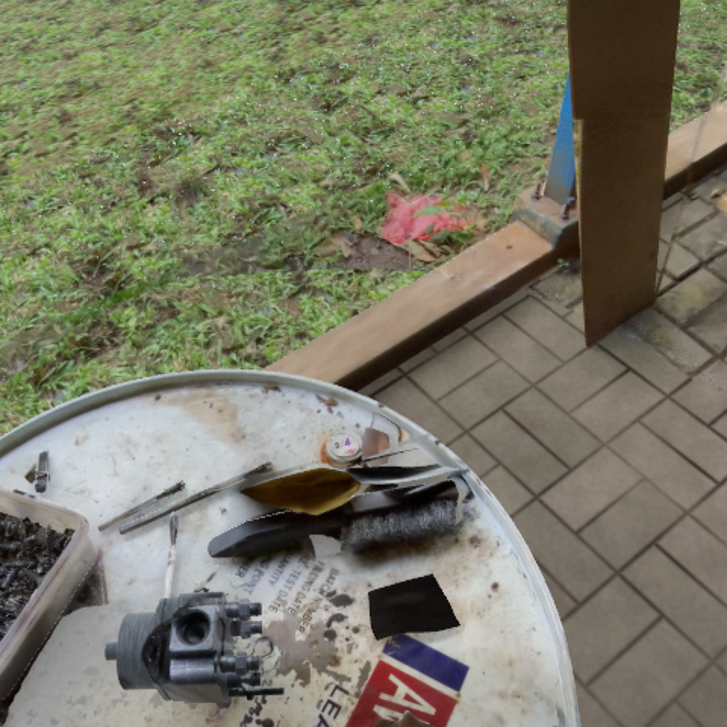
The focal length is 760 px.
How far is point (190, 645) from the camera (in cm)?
50.0
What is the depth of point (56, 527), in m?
0.646
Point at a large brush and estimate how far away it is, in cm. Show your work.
Position in the image: (390, 514)
Edge pixels: (207, 552), (457, 502)
Size in pixels = sqrt((457 - 207)**2 + (552 - 502)**2) = 255 px
True size ~ 21.2 cm
Depth = focal length * true size / size in pixels = 760 * 21.2 / 255 = 63.2 cm
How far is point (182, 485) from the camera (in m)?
0.678
